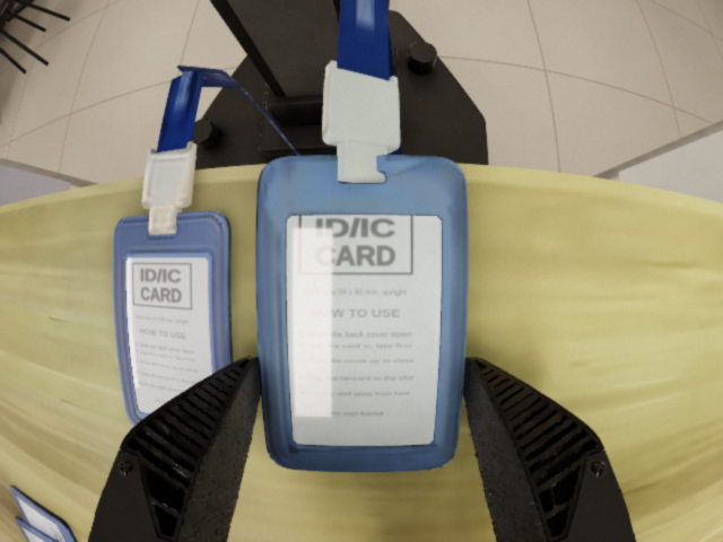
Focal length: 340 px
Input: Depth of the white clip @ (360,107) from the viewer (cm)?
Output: 10.1 cm
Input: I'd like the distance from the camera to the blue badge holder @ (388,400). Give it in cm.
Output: 10.7 cm
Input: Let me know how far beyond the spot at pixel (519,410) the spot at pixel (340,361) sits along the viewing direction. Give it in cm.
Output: 2.6 cm
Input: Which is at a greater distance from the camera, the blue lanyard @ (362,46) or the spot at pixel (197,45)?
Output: The spot at pixel (197,45)
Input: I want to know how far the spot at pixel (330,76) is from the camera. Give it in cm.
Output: 9.7 cm
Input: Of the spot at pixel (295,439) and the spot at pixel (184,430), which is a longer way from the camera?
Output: The spot at pixel (295,439)
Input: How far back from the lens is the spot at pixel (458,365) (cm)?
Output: 10.6 cm
